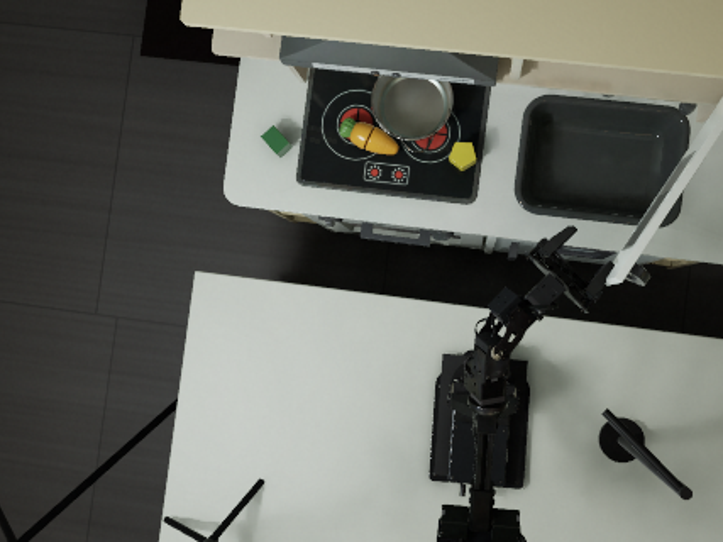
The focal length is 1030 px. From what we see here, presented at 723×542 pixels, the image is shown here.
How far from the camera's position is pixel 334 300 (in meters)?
1.69

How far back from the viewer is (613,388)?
1.64 m

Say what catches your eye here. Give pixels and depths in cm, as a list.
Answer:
- toy carrot (386, 144): 153.7 cm
- pot (393, 112): 156.7 cm
- green block (276, 143): 154.9 cm
- microwave door (703, 148): 114.3 cm

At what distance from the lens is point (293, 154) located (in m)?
1.58

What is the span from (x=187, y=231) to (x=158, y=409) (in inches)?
14.89

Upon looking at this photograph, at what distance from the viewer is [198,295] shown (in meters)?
1.71

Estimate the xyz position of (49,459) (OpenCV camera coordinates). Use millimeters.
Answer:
(-661, 401, 2176)

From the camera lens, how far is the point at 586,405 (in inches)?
64.50

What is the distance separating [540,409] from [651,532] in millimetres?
254

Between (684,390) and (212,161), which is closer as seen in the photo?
(684,390)

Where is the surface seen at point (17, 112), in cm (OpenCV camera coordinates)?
(-74.3, -34.2, 221.5)

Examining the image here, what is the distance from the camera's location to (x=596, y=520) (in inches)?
64.15

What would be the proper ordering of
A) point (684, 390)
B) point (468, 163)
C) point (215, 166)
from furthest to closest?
point (215, 166)
point (684, 390)
point (468, 163)

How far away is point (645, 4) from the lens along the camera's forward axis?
114.3cm

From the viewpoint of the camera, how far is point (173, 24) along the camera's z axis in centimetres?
218.1

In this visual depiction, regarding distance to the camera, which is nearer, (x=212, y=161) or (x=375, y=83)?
(x=375, y=83)

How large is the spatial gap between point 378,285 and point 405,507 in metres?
0.58

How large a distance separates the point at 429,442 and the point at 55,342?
3.061ft
